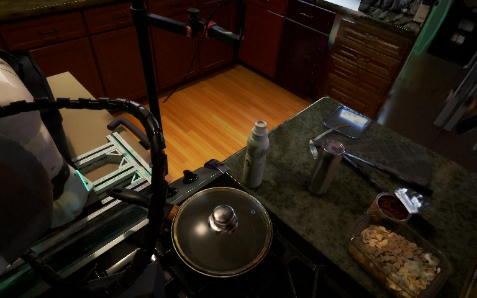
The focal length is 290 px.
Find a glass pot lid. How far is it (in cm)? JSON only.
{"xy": [218, 230], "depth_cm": 53.7}
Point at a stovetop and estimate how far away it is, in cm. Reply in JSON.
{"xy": [259, 288], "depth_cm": 55.7}
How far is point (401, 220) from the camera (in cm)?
66.2
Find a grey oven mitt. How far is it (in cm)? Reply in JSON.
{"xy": [418, 169], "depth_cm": 84.7}
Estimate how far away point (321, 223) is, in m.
0.703
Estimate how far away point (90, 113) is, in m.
1.098
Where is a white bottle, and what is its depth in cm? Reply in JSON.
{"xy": [261, 146], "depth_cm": 66.0}
